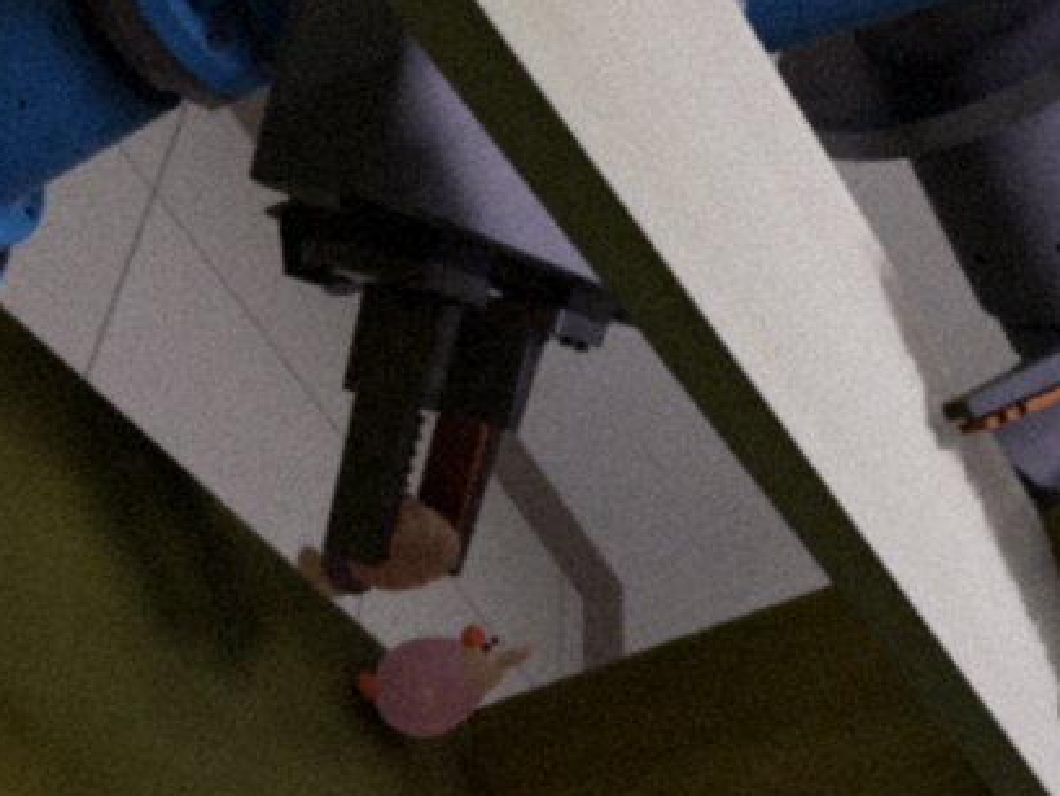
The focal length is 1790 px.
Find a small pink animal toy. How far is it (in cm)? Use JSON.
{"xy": [460, 680], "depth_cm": 48.6}
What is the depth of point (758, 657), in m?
0.496
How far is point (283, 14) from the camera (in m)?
0.750
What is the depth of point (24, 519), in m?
0.390
